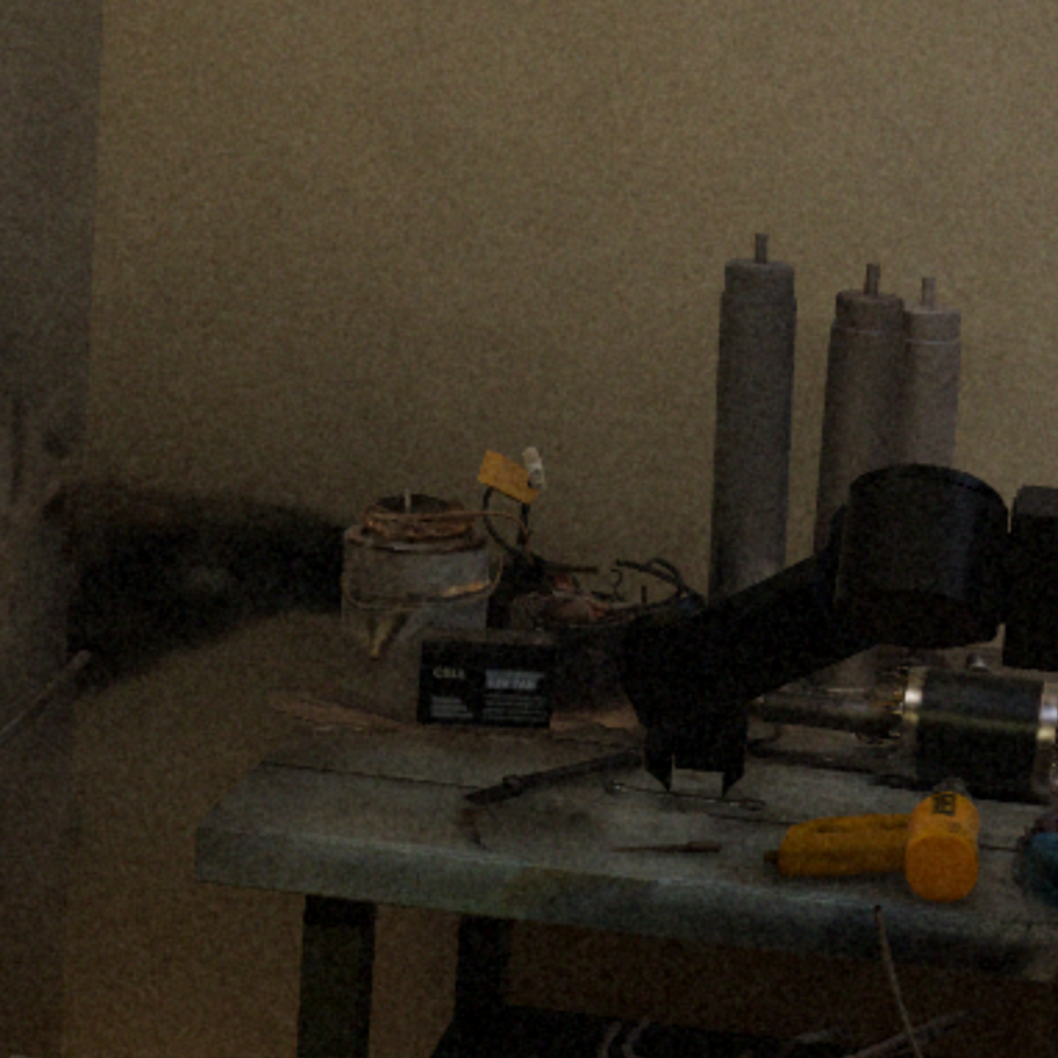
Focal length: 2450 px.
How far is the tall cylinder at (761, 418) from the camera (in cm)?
290.7
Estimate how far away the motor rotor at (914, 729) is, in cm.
262.7
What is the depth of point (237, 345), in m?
3.42
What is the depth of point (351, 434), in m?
3.42
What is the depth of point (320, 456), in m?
3.43
